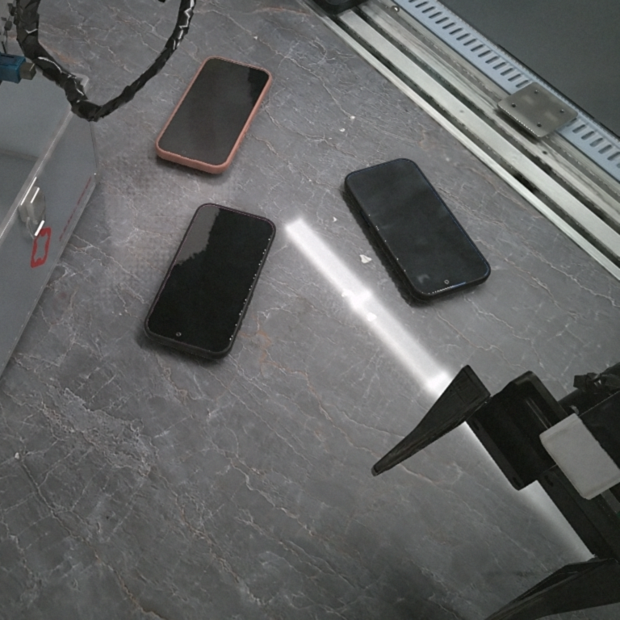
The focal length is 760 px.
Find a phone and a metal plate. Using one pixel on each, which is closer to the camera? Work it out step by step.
Phone: at (208, 276), depth ≈ 64.6 cm
Metal plate: at (539, 109), depth ≈ 75.8 cm
Depths: 64.6 < 75.8
Closer to the camera: phone
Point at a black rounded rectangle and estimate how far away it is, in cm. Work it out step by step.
Location: (173, 344)
Edge pixels: (170, 264), (253, 296)
Apparent span = √((253 - 170)² + (296 - 264)²) = 89 px
Real span ≈ 7.7 cm
Depth = focal length · real span / apparent span = 760 · 7.7 / 89 = 65.8 cm
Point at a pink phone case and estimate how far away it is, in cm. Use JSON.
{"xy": [190, 162], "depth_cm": 71.5}
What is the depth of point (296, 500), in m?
0.56
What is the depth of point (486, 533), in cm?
54.4
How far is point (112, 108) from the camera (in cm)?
38.2
